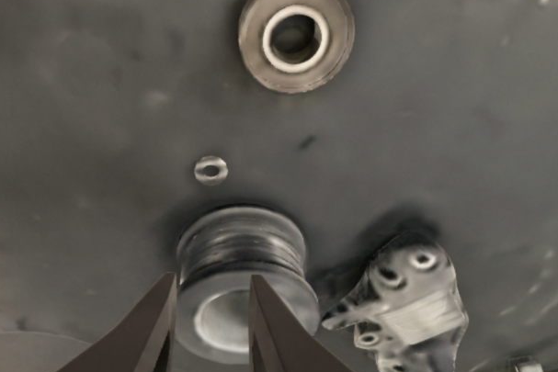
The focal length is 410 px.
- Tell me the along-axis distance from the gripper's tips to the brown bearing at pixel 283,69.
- roughly 0.041 m
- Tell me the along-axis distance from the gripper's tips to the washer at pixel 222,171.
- roughly 0.055 m
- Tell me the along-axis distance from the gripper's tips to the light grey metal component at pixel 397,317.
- roughly 0.045 m
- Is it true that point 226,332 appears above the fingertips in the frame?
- no
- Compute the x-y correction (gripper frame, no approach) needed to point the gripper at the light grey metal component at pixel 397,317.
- 0.078 m to the right and 0.056 m down
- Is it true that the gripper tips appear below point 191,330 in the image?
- no
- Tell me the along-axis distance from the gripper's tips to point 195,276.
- roughly 0.027 m
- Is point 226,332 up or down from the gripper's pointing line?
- down
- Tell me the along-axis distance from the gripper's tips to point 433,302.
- roughly 0.043 m
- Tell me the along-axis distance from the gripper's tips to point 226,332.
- roughly 0.036 m
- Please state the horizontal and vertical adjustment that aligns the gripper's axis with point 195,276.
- 0.007 m to the left and 0.018 m down
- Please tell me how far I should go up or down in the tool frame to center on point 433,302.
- 0.046 m down
